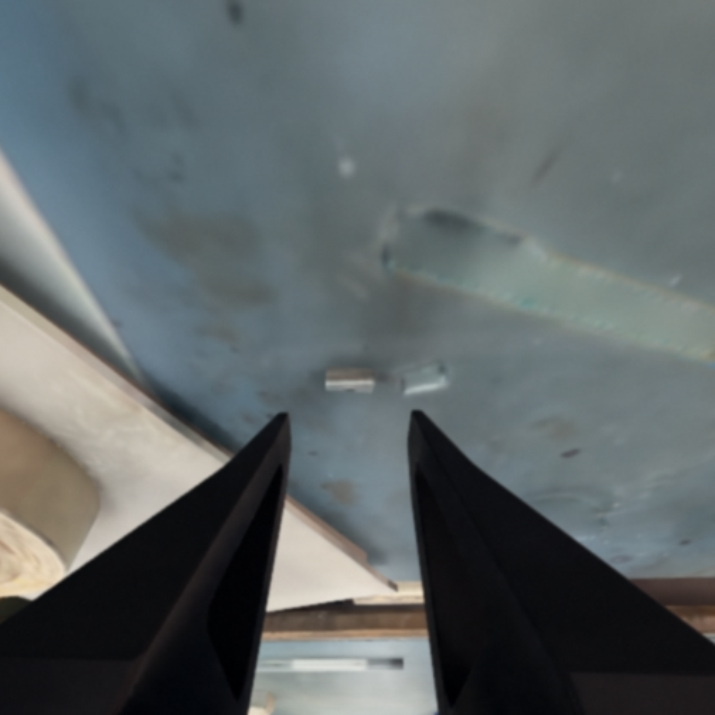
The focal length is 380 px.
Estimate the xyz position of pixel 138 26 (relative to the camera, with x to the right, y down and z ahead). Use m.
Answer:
(-0.042, -0.064, 0.069)

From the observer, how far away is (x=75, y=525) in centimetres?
14.1

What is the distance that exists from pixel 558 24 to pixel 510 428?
0.422 ft

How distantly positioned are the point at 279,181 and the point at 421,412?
7.1 cm

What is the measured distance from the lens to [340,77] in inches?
2.96

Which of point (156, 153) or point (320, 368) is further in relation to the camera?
point (320, 368)

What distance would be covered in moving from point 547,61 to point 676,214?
0.053 m

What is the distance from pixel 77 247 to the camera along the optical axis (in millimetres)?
100

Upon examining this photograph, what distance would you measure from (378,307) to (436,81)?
58 millimetres

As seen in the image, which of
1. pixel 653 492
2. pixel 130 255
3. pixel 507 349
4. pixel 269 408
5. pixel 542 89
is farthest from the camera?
pixel 653 492

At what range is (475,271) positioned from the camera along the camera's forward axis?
106mm

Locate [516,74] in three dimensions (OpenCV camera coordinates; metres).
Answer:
(0.032, -0.058, 0.075)

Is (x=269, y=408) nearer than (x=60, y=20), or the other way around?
(x=60, y=20)

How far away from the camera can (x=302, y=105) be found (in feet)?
0.257

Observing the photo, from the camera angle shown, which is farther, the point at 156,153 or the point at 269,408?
the point at 269,408

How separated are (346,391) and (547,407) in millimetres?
78

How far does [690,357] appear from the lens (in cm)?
13.0

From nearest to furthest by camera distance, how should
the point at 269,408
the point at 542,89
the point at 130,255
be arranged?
the point at 542,89 < the point at 130,255 < the point at 269,408

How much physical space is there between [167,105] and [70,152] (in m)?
0.027

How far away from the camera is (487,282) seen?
0.109 m

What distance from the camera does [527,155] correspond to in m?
0.086

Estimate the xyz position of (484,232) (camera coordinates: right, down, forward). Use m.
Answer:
(0.033, -0.033, 0.099)

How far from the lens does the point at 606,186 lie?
0.298 feet
